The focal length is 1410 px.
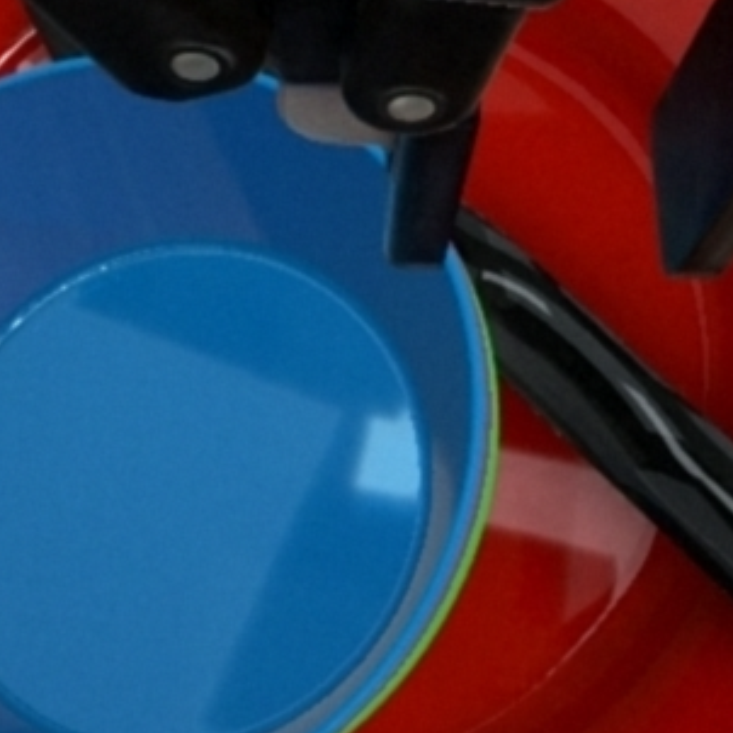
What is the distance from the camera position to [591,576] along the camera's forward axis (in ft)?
0.811

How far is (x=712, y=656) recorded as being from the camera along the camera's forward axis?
227 millimetres

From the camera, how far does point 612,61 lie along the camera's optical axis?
0.273 meters

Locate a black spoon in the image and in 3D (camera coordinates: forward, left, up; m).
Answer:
(530, 321), at (0.236, -0.027, 0.008)

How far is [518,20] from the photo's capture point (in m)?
0.108

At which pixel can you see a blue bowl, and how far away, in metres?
(20, 520), 0.251 metres

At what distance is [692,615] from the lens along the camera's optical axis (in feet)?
0.766
